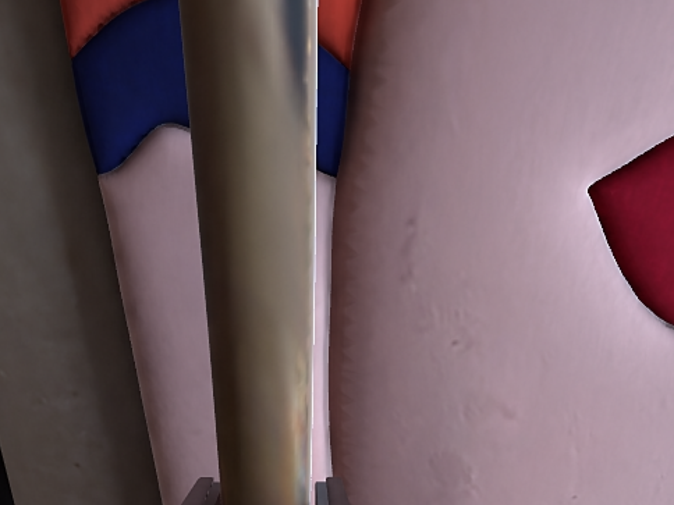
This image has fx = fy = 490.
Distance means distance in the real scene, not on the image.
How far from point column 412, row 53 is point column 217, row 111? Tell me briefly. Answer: Around 88 mm.
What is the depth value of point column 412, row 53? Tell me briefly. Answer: 150 mm, roughly.
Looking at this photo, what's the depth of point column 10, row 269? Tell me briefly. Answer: 191 mm, roughly.
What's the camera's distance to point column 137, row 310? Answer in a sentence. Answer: It's 174 mm away.
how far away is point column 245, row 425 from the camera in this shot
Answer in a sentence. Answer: The camera is 99 mm from point column 245, row 425.
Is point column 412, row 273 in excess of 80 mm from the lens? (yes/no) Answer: Yes.
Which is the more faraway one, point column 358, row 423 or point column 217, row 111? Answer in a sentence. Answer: Point column 358, row 423 lies farther out.
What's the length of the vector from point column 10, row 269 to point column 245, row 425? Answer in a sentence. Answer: My estimate is 149 mm.
